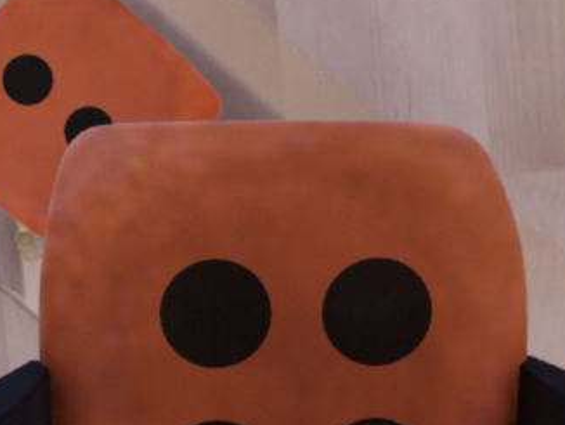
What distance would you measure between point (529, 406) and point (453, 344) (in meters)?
0.01

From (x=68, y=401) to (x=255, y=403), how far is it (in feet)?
0.10

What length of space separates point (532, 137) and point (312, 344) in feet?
0.81

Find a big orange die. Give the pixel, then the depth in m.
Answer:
(240,342), 0.099 m

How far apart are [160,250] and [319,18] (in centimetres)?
23.0

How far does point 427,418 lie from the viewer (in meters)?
0.10

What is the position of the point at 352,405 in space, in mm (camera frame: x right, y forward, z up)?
(11, 103, -30)

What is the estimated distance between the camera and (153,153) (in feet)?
0.32

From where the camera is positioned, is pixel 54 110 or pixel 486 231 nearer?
pixel 486 231

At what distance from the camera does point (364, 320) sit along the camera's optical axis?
101 millimetres

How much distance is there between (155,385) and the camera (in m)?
0.10

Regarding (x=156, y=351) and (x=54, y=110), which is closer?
(x=156, y=351)

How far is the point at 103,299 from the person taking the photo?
0.10 m

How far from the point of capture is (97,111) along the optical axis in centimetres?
21.3

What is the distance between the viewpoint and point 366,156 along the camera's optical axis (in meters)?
0.10

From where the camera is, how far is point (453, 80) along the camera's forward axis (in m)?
0.31

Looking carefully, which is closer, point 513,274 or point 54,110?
point 513,274

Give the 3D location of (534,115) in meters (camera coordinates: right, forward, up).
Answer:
(0.117, 0.315, 0.045)
